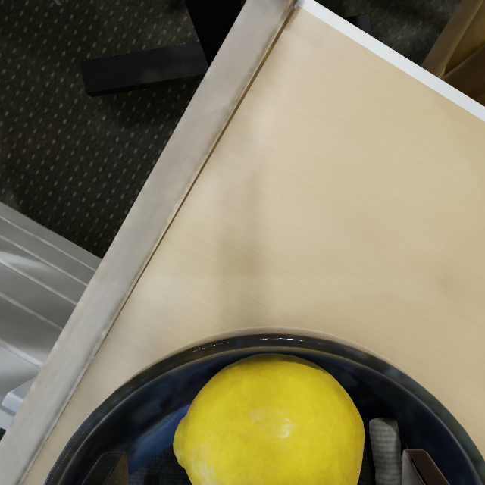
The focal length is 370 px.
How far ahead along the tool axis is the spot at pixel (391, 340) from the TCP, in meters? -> About 0.071 m.
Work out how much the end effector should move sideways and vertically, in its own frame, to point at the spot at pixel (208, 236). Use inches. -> It's 1.2 in left and 2.8 in up in the gripper's frame.
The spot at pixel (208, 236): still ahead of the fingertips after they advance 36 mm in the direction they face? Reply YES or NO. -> YES
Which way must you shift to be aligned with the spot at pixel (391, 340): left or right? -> Easy: right.
